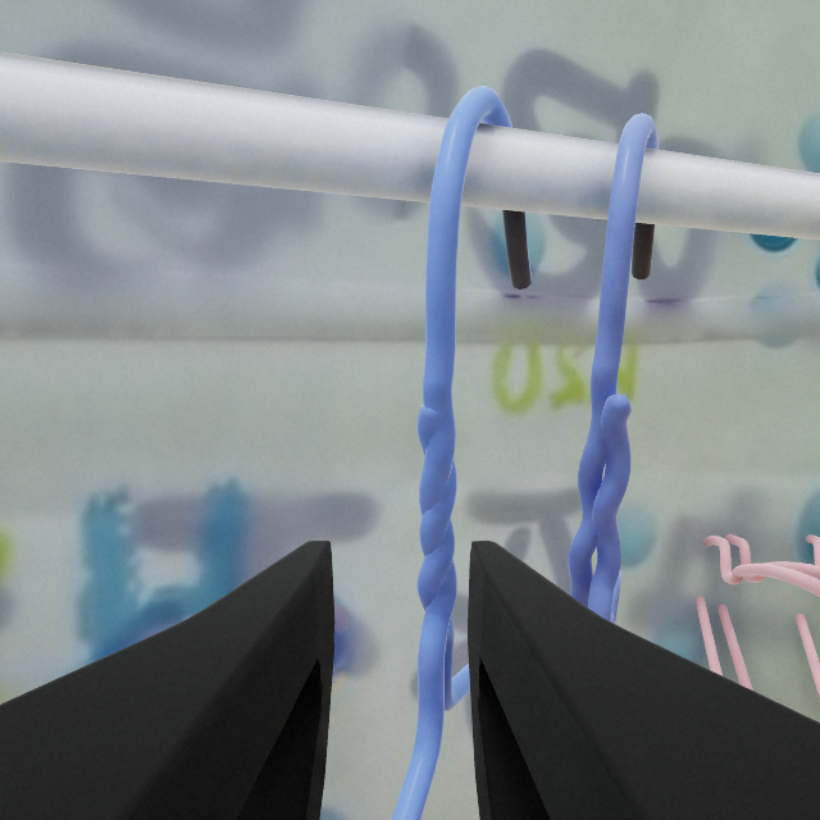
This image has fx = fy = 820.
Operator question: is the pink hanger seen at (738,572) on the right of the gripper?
Yes.
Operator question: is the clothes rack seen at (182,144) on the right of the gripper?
No.
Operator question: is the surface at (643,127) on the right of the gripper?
Yes.
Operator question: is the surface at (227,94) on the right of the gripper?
No.
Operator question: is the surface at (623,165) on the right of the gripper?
Yes.
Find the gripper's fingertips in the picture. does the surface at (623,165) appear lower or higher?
The surface at (623,165) is higher in the picture.
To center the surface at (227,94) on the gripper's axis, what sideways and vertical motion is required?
Move the gripper 2.2 centimeters left and 5.5 centimeters up.
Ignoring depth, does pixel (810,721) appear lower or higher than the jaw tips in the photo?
Pixel (810,721) is lower in the photo.
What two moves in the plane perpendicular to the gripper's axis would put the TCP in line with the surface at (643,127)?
To line the gripper up with the surface at (643,127) in its own frame, it should move 3.8 centimeters right and 4.9 centimeters up.
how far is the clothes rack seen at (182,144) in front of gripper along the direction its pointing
Still 2.4 centimeters.
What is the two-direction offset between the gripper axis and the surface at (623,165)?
Aligning the claw with the surface at (623,165) in the tool frame takes 3.3 centimeters right and 4.4 centimeters up.
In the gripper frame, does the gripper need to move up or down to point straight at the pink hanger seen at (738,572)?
It's down.
